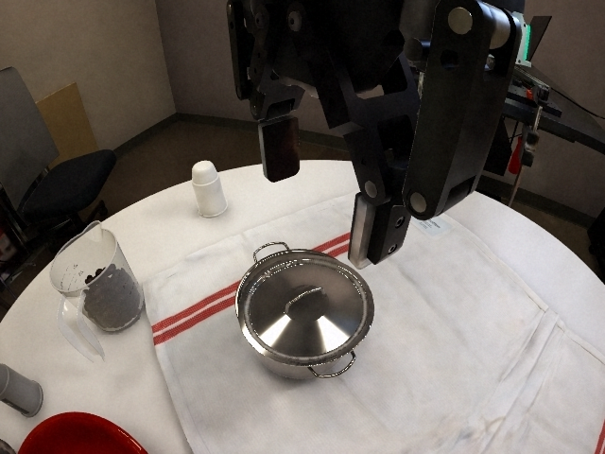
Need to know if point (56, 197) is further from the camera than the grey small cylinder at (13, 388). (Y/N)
Y
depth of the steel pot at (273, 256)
251 mm
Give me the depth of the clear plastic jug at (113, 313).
243 mm
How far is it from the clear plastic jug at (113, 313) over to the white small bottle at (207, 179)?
198 mm
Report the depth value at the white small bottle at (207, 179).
362 mm
